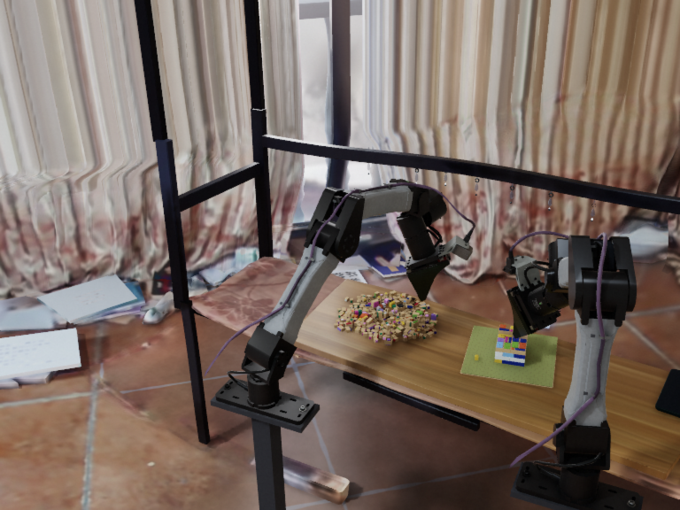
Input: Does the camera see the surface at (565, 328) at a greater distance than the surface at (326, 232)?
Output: yes
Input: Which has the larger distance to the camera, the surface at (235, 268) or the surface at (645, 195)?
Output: the surface at (235, 268)
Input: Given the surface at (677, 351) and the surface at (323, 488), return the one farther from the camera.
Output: the surface at (677, 351)
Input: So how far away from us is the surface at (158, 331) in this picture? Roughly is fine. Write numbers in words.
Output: two hundred seventy centimetres
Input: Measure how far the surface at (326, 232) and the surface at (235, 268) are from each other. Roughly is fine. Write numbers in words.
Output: one hundred fifty-one centimetres
